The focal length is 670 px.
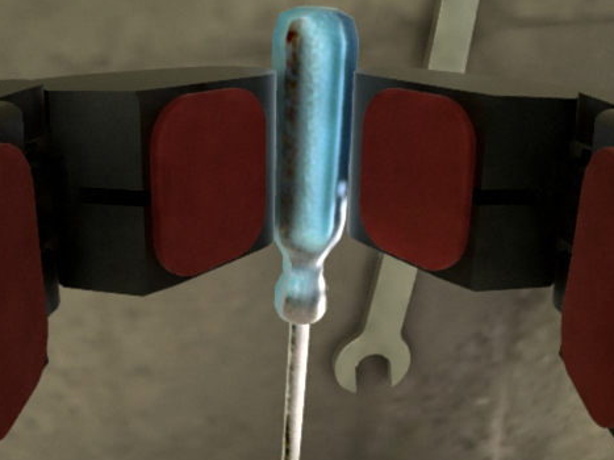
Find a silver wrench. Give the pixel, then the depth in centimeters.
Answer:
[452, 41], 21.9 centimeters

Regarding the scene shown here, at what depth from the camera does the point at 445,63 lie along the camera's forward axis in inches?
8.76

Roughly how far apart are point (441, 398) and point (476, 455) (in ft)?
0.161

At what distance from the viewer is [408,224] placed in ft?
0.436

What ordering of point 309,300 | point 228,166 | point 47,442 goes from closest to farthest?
point 228,166, point 309,300, point 47,442

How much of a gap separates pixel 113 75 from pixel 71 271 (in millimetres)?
42

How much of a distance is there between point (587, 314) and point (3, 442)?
275 millimetres

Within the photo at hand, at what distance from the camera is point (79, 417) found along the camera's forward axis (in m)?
0.275

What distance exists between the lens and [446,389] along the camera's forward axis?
0.295 meters

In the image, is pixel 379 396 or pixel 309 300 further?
pixel 379 396

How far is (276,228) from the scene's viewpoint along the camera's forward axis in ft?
0.525

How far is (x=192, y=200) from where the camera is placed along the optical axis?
0.120 m

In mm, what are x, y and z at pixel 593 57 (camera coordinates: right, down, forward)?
(112, -65, 236)

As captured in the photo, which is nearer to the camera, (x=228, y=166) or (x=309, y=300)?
(x=228, y=166)

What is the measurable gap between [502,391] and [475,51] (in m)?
0.161

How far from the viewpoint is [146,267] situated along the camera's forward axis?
11.8cm

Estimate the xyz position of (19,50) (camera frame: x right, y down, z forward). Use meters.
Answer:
(-0.098, -0.060, 0.206)

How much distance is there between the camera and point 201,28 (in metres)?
0.212
